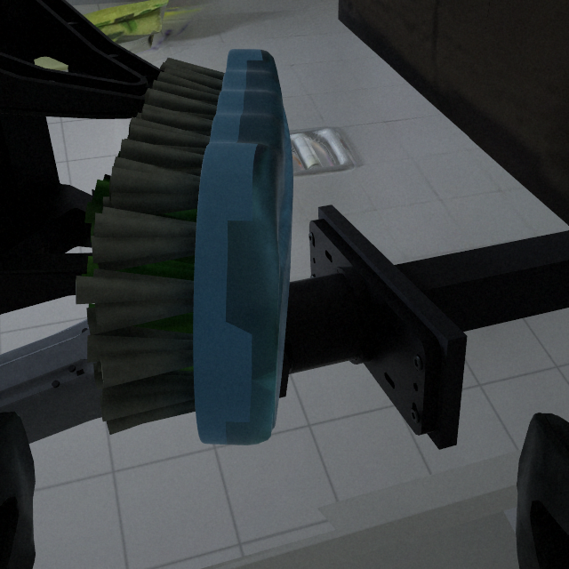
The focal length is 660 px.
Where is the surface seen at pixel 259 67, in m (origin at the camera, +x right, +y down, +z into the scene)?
(-0.007, -0.058, 0.176)

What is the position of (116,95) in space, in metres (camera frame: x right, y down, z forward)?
(-0.041, -0.046, 0.160)

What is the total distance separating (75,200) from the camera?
0.231 metres

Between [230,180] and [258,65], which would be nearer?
[230,180]

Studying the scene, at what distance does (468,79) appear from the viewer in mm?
310

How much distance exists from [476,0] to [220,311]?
241 millimetres

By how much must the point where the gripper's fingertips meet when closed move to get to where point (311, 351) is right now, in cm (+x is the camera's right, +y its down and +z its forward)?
(2.0, 1.9, 33.6)

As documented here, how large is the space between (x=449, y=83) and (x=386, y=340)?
0.169m

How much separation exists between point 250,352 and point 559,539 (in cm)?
5.3

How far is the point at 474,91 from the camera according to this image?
30.7cm

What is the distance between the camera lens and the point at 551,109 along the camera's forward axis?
0.255 metres

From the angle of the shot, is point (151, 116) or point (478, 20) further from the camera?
point (478, 20)

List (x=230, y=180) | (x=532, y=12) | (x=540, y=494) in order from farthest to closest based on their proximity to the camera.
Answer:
(x=532, y=12), (x=230, y=180), (x=540, y=494)

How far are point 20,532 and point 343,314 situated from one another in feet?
1.154

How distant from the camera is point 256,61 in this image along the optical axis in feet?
0.584

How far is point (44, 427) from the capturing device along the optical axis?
420 millimetres

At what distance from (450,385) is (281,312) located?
0.292 m

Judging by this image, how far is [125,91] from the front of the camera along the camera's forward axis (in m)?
0.167

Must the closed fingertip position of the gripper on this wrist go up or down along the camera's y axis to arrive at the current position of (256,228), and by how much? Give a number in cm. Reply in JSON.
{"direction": "up", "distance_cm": 3.4}

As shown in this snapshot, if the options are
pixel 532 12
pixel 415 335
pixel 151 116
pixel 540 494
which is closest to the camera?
pixel 540 494

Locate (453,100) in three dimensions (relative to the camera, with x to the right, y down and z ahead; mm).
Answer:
(84, -91, 328)

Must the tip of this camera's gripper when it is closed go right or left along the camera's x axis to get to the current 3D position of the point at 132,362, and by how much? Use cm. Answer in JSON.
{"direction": "left", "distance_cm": 2.4}

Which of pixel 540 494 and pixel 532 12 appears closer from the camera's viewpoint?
pixel 540 494

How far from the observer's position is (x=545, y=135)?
26.2 centimetres

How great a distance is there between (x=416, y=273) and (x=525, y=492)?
38.6 centimetres

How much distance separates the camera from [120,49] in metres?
0.185

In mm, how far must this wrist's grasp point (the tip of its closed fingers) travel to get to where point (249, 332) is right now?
20
